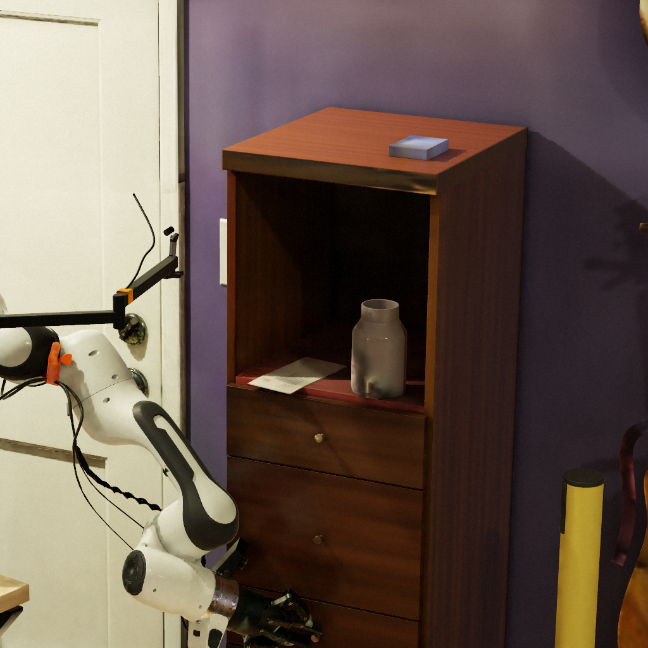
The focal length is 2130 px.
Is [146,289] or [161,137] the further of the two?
[161,137]

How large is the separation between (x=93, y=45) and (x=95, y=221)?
334mm

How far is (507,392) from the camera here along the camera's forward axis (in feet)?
11.980

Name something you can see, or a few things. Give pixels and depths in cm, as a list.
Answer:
- box (431, 146): 331.5 cm
- barrier post (587, 497): 333.6 cm
- envelope (306, 369): 350.9 cm
- jar (383, 356): 335.0 cm

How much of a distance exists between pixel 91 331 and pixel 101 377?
0.087 metres

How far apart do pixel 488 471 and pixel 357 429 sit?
1.110ft

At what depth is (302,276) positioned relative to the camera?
3658 millimetres

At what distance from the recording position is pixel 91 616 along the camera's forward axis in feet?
13.978

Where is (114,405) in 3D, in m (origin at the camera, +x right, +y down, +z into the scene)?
(-0.334, 0.129, 3.385)

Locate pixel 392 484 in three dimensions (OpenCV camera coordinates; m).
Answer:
(0.109, 0.256, 3.387)

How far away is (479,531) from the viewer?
3.618 metres

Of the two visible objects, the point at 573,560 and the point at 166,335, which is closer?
the point at 573,560

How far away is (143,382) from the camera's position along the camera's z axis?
4.032 metres

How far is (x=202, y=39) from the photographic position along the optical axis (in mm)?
3797

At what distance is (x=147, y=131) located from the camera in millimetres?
3893

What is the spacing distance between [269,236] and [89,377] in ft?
1.265

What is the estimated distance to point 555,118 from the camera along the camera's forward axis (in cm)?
355.2

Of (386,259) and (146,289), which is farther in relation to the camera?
(386,259)
